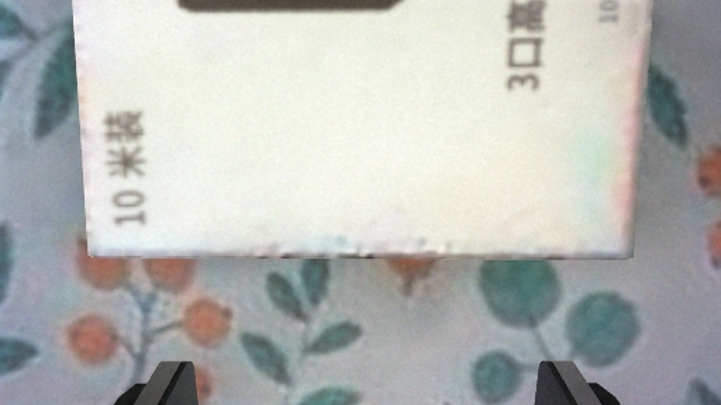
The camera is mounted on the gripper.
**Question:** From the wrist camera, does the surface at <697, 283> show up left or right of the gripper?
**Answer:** Right

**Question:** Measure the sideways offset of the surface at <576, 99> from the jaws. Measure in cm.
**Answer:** Right by 6.1cm

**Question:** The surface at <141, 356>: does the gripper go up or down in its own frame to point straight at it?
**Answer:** Down

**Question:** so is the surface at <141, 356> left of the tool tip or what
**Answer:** Yes

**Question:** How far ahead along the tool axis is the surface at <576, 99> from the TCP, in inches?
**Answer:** About 1.5in

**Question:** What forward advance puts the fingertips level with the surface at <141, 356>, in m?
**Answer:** About 0.067m

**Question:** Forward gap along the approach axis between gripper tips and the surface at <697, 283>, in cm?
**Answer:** About 7.2cm

